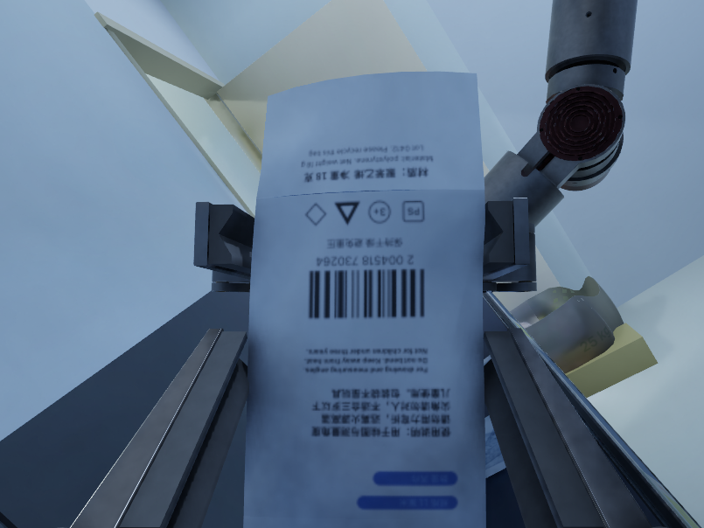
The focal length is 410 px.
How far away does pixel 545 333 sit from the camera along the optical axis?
177.6cm

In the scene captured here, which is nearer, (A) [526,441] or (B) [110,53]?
(A) [526,441]

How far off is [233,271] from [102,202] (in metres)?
0.592

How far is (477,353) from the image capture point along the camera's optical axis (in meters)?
0.129

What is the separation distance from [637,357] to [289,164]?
6.563 ft

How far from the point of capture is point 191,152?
1102 mm

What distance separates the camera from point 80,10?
3.411 ft

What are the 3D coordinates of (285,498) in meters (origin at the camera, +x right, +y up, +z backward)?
(-0.021, -0.074, -0.130)

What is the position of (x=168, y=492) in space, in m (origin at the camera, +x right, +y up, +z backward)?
(-0.036, -0.046, -0.083)

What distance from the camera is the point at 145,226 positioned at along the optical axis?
0.699 metres

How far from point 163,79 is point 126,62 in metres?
0.458

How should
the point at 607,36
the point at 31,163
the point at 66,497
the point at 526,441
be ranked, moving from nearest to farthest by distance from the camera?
the point at 526,441 < the point at 66,497 < the point at 607,36 < the point at 31,163

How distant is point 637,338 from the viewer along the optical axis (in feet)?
5.413

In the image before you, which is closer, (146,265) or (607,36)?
(607,36)

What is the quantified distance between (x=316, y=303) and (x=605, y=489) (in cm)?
8.8

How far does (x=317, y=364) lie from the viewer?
5.16 inches

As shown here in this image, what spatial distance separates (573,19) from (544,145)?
138 mm

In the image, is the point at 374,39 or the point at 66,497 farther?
the point at 374,39

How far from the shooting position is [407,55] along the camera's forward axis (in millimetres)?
1846

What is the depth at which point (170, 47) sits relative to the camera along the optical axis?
1.580 metres

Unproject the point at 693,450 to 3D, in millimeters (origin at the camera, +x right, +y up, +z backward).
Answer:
(1114, -610, -1284)

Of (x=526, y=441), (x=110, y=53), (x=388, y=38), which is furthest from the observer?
(x=388, y=38)

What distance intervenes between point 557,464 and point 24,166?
66.7 centimetres
